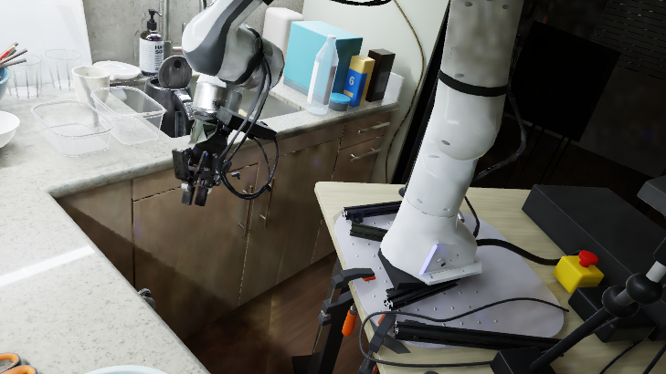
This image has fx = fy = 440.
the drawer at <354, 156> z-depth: 1765 mm.
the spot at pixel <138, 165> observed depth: 1010 mm.
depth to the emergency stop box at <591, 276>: 997 mm.
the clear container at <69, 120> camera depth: 1091 mm.
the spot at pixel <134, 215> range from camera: 1095 mm.
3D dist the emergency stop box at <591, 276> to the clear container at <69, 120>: 1298 mm.
